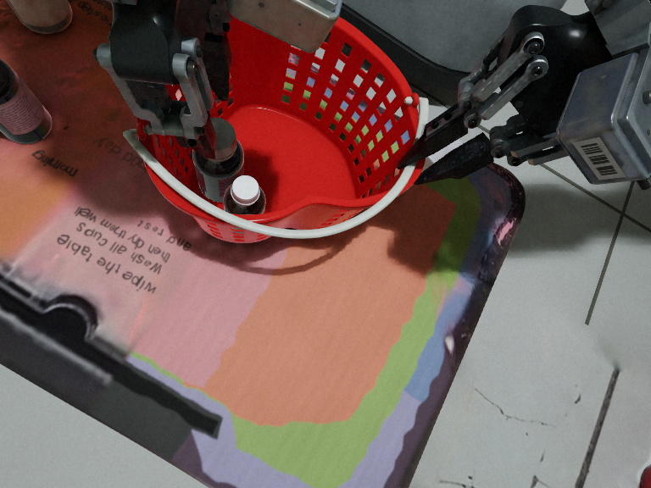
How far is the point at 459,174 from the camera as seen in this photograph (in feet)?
0.909

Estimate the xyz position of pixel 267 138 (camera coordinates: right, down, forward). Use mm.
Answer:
(-61, -111, 407)

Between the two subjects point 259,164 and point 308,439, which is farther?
point 259,164

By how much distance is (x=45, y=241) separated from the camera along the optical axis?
0.342 metres

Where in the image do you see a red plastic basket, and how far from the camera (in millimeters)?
(321, 169), 413 millimeters

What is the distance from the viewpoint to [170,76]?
0.162 meters

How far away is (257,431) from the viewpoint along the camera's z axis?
342 mm

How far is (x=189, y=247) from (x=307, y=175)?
0.456 feet

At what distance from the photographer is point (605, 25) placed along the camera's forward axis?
0.591 ft

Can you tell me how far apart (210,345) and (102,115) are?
9.73 inches

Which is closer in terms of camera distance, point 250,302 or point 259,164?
point 250,302

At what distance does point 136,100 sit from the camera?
18.7 centimetres

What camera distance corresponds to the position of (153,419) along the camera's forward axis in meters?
0.327

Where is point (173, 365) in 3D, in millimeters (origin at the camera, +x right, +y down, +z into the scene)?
(-133, 107, 340)

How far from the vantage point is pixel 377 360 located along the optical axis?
380mm

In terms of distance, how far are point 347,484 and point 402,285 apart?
191mm

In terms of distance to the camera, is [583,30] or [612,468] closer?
[583,30]

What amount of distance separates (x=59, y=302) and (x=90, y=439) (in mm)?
324
